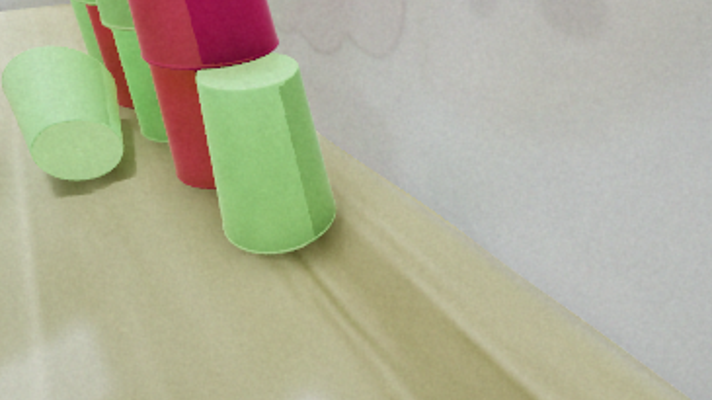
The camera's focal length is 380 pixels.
estimated depth of the green cup near x=80, y=94: 9.1 inches
width across the green cup near x=80, y=94: 2.5 inches
